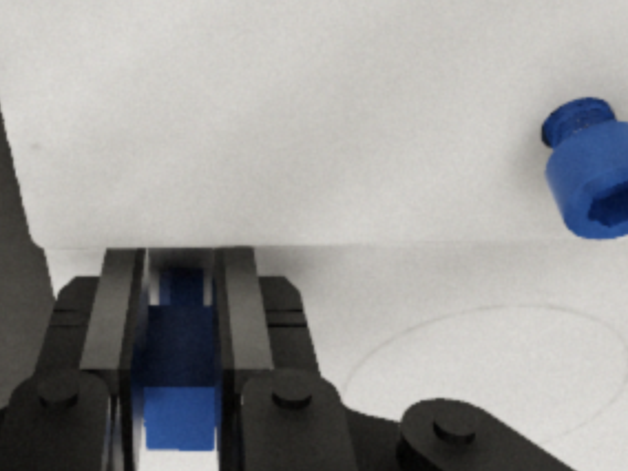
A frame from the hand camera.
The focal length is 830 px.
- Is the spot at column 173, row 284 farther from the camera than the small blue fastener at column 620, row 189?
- yes
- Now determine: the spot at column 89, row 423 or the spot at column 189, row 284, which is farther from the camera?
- the spot at column 189, row 284
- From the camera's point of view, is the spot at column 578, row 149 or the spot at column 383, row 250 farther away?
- the spot at column 383, row 250
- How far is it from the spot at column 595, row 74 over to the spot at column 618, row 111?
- about 0.8 centimetres
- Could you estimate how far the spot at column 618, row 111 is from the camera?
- about 11.5 centimetres
